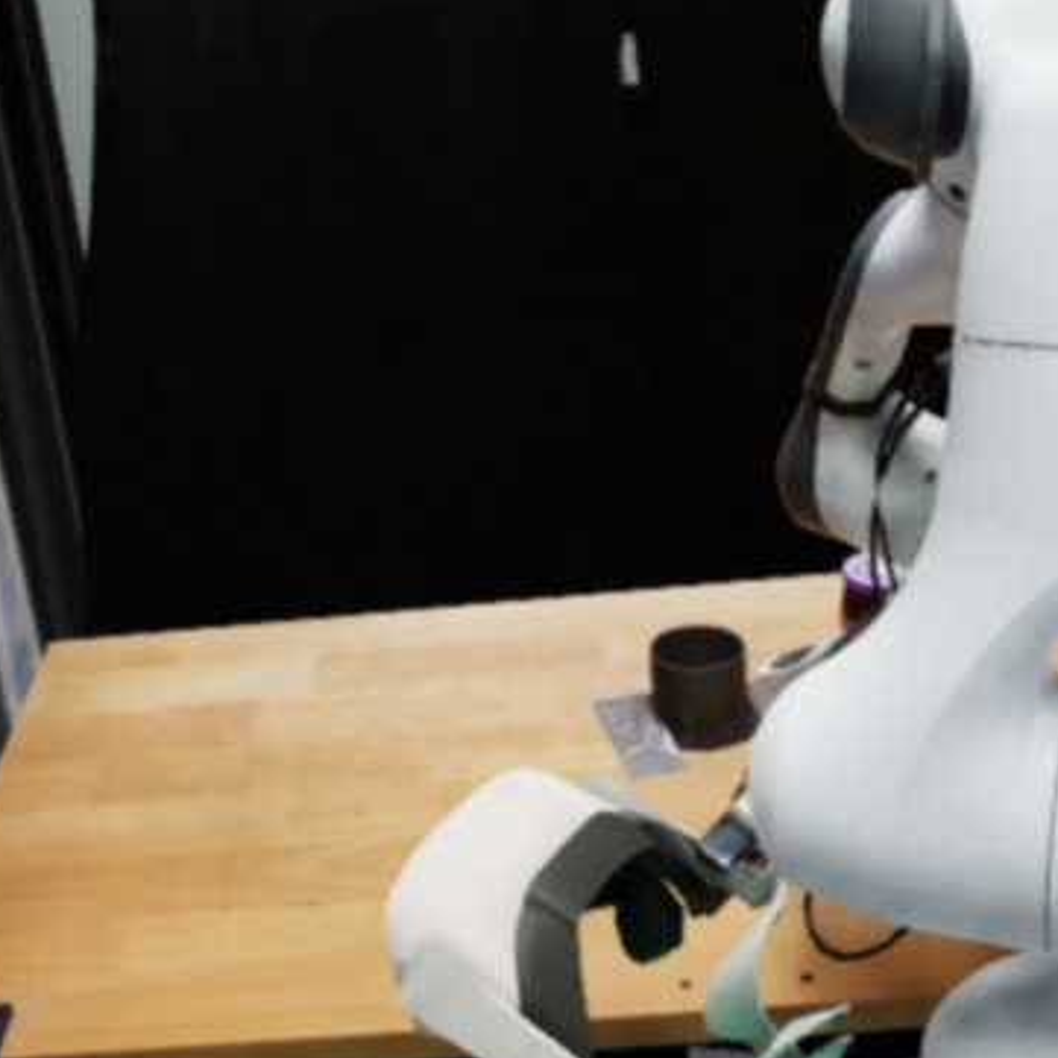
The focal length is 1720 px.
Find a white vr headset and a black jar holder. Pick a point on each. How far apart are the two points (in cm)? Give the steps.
White vr headset: at (485, 948), depth ~ 84.9 cm
Black jar holder: at (713, 687), depth ~ 140.4 cm
Gap across the image ~ 23.0 cm
Depth gap = 140.4 - 84.9 = 55.5 cm
Straight-line distance = sqrt(gap across the image**2 + depth gap**2) = sqrt(23.0**2 + 55.5**2) = 60.1 cm
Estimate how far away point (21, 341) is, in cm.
222.4
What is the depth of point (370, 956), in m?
1.223
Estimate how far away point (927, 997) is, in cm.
112.6
